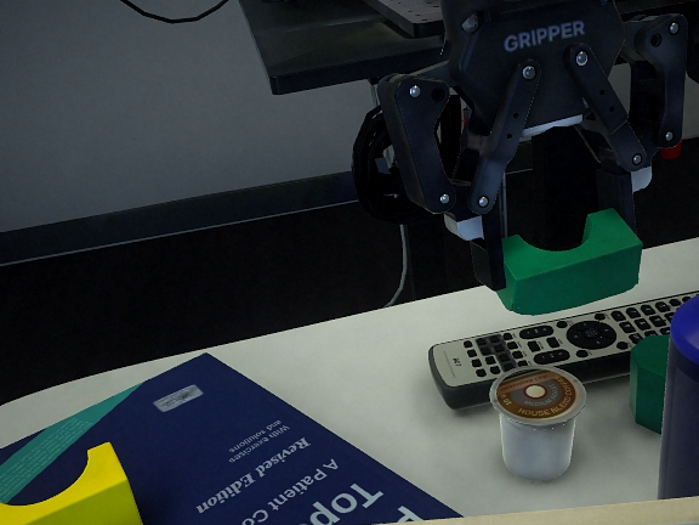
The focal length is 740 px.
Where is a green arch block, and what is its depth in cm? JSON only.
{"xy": [604, 231], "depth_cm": 34.8}
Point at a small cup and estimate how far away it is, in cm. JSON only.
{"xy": [550, 411], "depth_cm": 36.5}
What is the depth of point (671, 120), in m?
0.340
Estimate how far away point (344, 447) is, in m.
0.366
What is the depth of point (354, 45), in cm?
66.4
